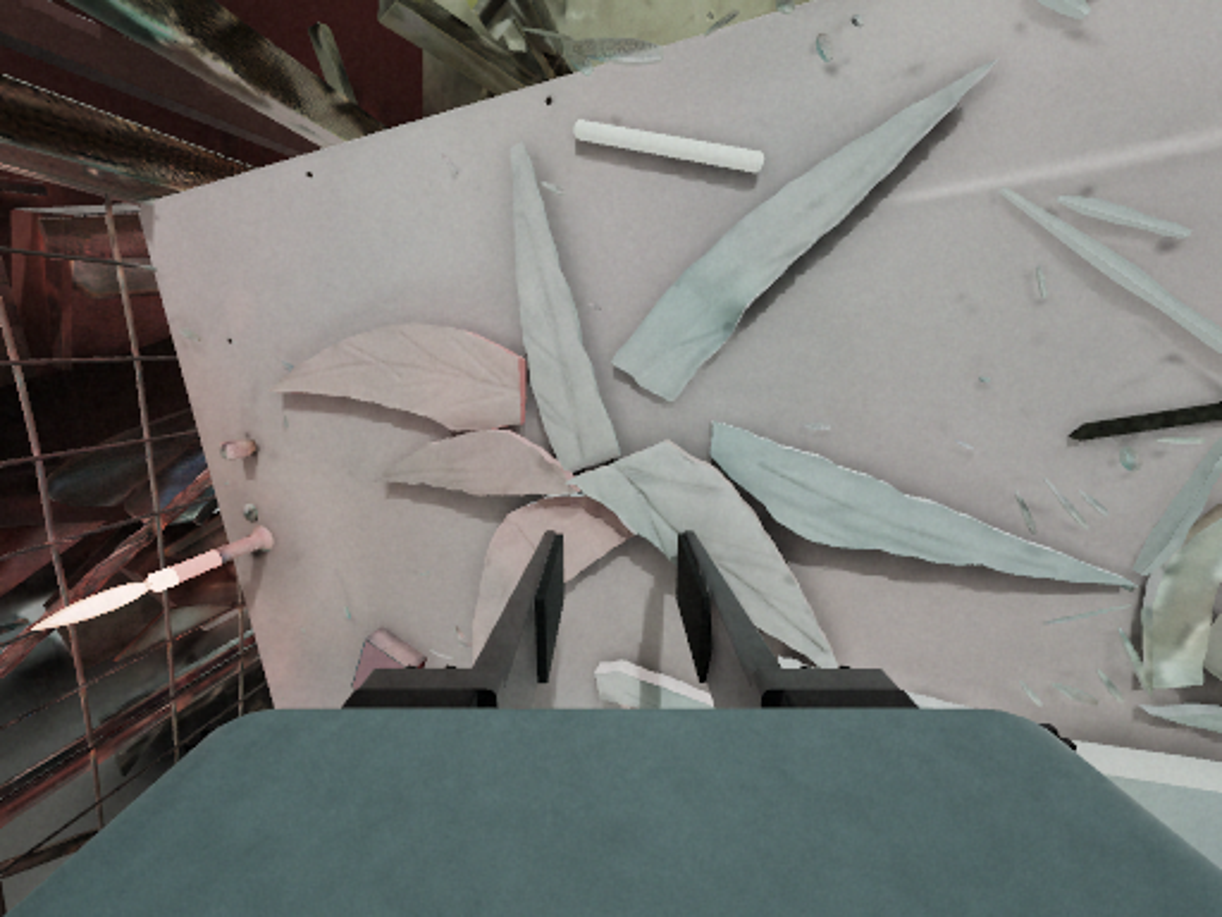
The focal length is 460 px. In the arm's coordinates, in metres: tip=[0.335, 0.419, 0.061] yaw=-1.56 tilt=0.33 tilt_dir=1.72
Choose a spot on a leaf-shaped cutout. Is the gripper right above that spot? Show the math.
Leaf-shaped cutout: at (667, 495)
Going straight down, the gripper lands at: (649, 521)
Gap right in the picture ~ 0.013 m
Gap up in the picture ~ 0.023 m
Picture right, in the arm's axes = (cos(yaw), sin(yaw)) = (cos(-1.56), sin(-1.56)) = (0.011, -1.000)
Picture up, in the arm's axes = (-sin(yaw), cos(yaw)) = (1.000, 0.011)
Move = gap right * picture right + gap up * picture up = 0.013 * (0.011, -1.000) + 0.023 * (1.000, 0.011) = (0.023, -0.013) m
Target = tip + move = (0.335, 0.419) + (0.023, -0.013) = (0.358, 0.406) m
Length of the move = sqrt(0.023**2 + (-0.013)**2) = 0.026 m
Lined up (within 0.02 m)? 0.026 >= 0.02, so no
